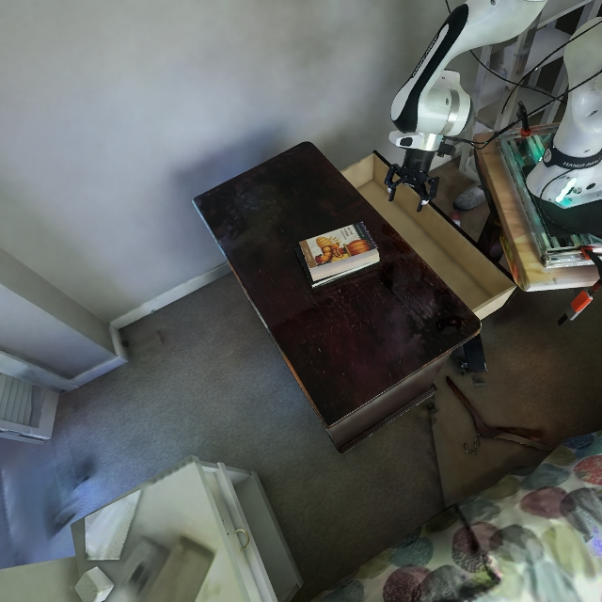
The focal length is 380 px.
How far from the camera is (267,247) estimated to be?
1192mm

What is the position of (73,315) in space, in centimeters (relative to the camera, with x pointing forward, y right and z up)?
(168.3, -101.6, -6.5)

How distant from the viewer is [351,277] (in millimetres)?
1100

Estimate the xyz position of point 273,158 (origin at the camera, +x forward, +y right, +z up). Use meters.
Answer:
(1.381, -0.102, 0.523)

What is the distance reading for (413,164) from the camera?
1006 mm

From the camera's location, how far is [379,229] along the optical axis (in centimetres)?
116.7

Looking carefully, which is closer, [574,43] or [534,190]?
[574,43]

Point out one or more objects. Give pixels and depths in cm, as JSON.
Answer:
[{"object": "wooden clothes hanger", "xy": [482, 424], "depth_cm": 157.3}, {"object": "grey slipper", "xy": [472, 195], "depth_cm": 208.7}, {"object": "book", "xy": [312, 286], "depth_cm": 109.4}]

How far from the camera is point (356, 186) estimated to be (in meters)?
1.631

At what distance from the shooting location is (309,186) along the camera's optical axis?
4.233 feet

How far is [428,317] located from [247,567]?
2.781ft

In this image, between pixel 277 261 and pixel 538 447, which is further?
pixel 538 447

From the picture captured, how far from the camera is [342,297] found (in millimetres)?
1072

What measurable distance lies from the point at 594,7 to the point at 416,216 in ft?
3.884

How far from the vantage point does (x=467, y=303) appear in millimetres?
1318

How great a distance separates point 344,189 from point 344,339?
53.9 cm

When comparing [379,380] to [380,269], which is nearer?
[379,380]

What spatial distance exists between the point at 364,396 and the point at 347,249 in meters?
0.402
